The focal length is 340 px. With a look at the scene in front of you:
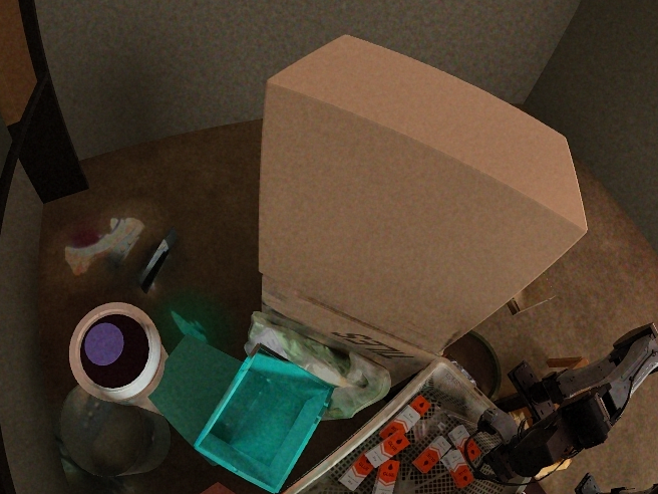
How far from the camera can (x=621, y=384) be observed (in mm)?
345

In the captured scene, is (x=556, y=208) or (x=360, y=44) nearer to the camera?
(x=556, y=208)

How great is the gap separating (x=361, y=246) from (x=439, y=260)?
109 millimetres

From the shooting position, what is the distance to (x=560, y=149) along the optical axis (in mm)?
380

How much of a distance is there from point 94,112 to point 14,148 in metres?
0.76

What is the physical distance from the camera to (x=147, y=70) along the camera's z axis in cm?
115.1

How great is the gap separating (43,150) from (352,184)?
1.32 metres

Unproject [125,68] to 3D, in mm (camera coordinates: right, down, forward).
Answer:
(-864, -732, 1087)

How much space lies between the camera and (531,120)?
1.339 feet

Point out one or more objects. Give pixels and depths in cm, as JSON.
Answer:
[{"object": "teal plastic bin", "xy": [272, 443], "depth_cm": 59.6}, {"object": "loose glue boxes", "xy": [390, 473], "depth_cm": 60.6}, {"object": "brown carton", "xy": [470, 186], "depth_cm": 31.8}, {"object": "loose glue box", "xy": [458, 473], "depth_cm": 61.6}]

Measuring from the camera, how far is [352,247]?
0.47 m

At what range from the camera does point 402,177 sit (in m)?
0.35

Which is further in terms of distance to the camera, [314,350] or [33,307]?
[33,307]

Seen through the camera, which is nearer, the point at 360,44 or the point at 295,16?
the point at 360,44

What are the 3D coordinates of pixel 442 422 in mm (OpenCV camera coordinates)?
(272, 431, 710)

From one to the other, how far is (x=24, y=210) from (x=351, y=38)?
1329 millimetres

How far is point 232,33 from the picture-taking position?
1.20 metres

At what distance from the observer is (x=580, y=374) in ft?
1.88
